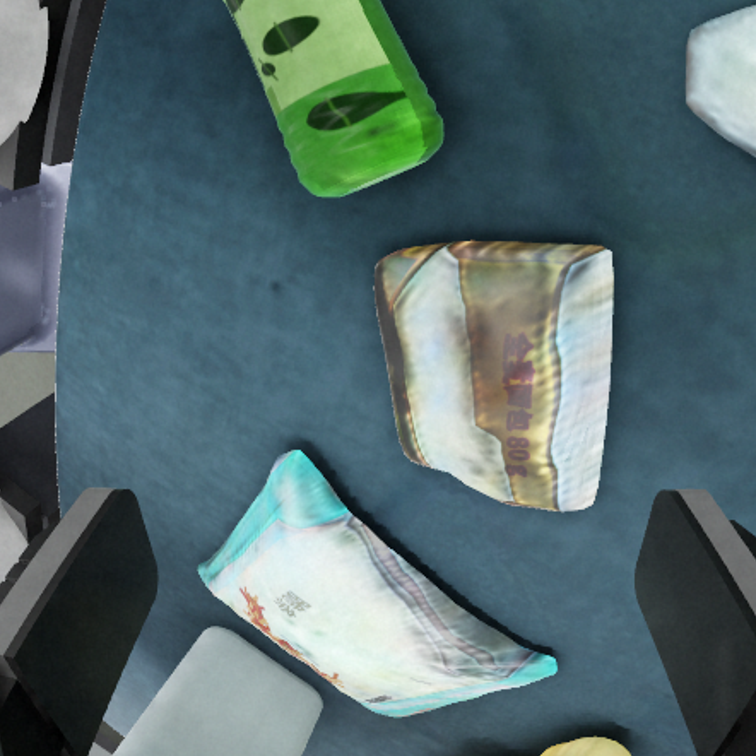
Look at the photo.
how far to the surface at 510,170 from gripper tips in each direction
Right: 4.8 cm, up: 4.6 cm, forward: 19.4 cm
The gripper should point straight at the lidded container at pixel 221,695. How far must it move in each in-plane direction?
Left: 15.4 cm, down: 34.3 cm
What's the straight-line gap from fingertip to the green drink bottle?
Approx. 19.4 cm
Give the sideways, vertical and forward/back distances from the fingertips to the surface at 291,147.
Left: 4.4 cm, up: 5.6 cm, forward: 16.6 cm
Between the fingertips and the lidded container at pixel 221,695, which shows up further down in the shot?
The lidded container at pixel 221,695
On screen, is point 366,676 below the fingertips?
Yes
